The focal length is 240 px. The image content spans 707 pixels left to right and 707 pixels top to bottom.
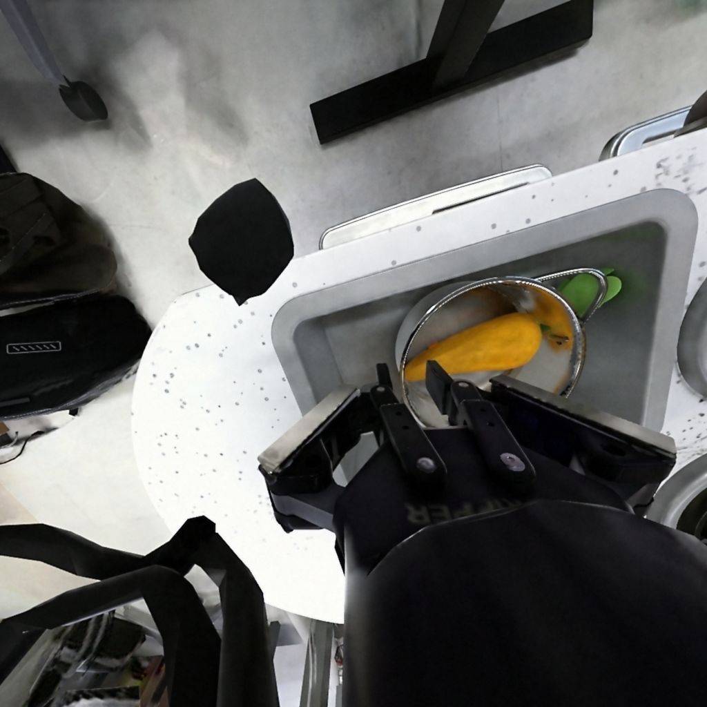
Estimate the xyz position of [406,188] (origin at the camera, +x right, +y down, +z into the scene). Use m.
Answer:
(0.136, -0.423, 0.609)

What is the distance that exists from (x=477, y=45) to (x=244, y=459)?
754 mm

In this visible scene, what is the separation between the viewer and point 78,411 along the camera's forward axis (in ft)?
2.809

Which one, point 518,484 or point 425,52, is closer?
point 518,484

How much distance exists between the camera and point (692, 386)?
0.164 meters

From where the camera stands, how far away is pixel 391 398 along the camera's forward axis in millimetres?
117

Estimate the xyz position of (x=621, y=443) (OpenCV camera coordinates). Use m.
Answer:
(0.089, 0.030, 0.079)

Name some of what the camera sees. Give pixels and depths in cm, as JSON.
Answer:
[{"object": "carrot plush", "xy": [497, 349], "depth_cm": 18.3}]

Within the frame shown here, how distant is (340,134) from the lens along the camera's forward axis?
553mm

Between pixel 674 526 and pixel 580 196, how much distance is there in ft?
0.912

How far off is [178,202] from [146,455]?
71.2 cm

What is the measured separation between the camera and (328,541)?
227 mm

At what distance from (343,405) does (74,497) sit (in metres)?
1.590

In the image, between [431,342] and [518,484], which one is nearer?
[518,484]

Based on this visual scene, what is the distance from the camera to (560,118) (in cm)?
55.7

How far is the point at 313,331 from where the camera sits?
196mm

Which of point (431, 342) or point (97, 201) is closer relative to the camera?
point (431, 342)

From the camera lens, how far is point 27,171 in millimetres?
609
